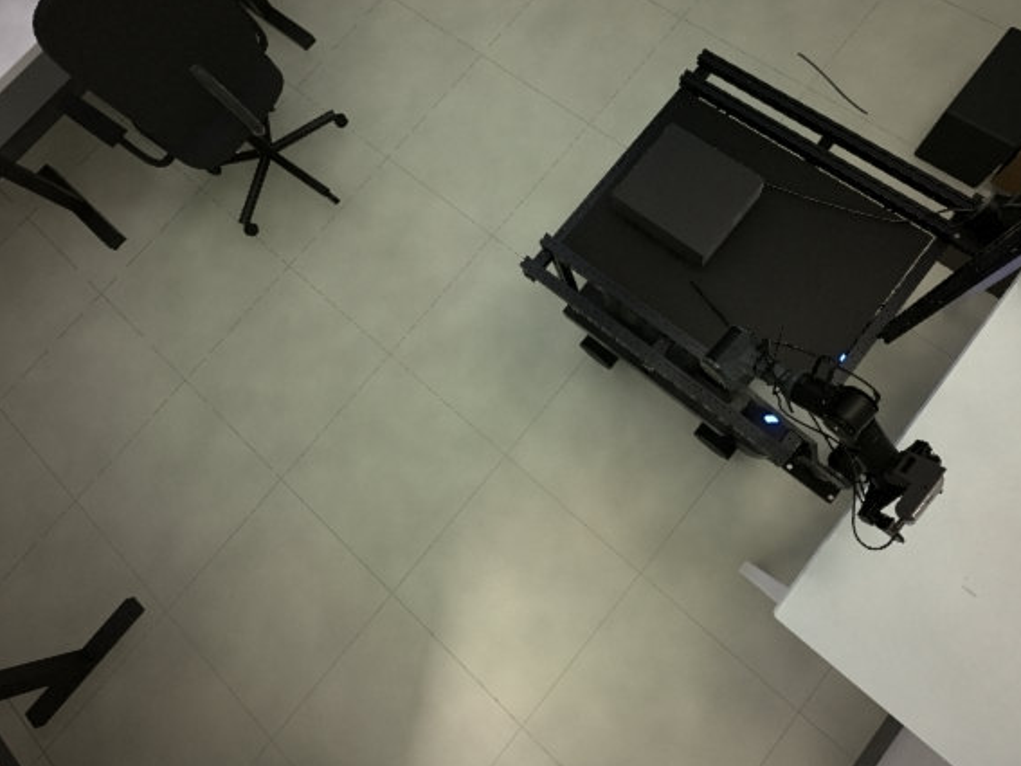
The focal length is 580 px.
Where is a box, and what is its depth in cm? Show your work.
Position in the image: (679, 204)
Edges: (639, 159), (734, 225)
Apparent size = √((734 − 639)² + (225 − 159)²) = 116 px
True size ≈ 26.8 cm
Depth = focal length × true size ÷ apparent size = 580 × 26.8 ÷ 116 = 134.0 cm
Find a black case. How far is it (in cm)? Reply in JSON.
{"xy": [1000, 89], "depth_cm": 186.2}
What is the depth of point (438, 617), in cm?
195.3
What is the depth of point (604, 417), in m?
2.041
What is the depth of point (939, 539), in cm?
113.9
